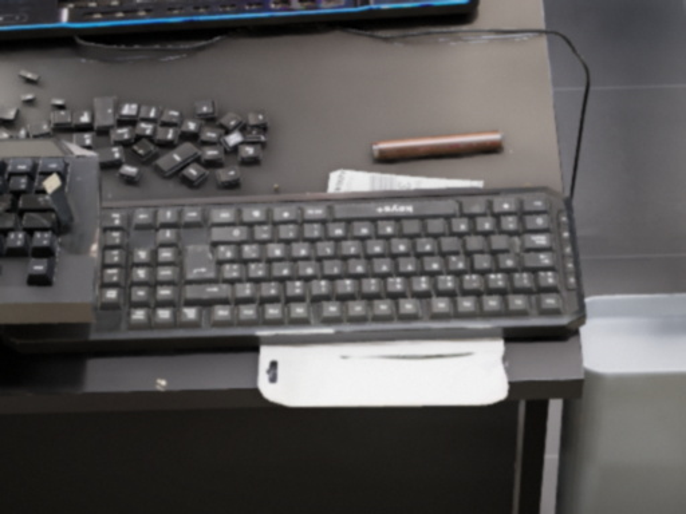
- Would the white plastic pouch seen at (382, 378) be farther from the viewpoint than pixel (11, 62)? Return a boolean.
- false
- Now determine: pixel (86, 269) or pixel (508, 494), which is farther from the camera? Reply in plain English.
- I'd go with pixel (508, 494).
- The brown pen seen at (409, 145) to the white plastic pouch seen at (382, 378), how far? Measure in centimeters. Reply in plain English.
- About 22 centimetres.
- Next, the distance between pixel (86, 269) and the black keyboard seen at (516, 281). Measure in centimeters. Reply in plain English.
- They're about 32 centimetres apart.
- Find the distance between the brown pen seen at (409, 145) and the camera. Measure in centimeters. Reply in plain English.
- Its depth is about 159 centimetres.
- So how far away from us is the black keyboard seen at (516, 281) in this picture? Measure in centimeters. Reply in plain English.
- Close to 149 centimetres.
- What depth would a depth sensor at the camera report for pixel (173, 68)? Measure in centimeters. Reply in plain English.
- The camera is 167 centimetres from pixel (173, 68).
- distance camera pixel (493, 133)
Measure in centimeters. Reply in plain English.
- The depth is 160 centimetres.
